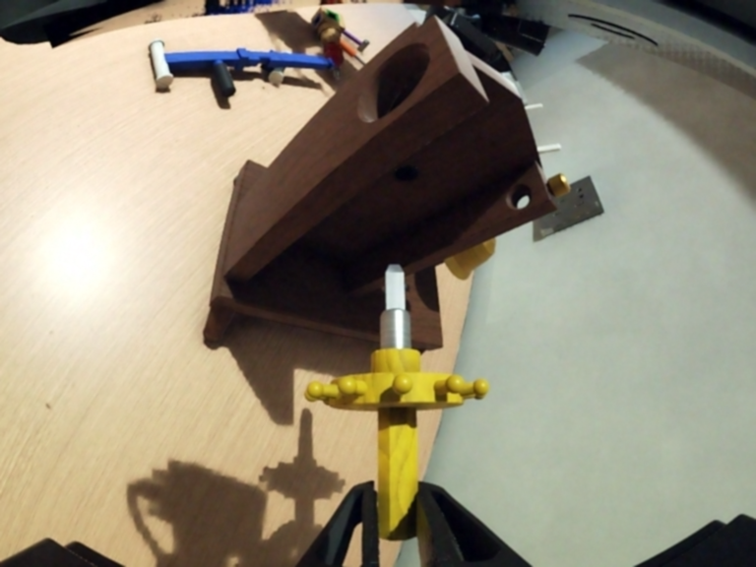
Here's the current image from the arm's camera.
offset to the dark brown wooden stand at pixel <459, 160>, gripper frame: Right: 0.029 metres, up: 0.125 metres, forward: 0.021 metres.
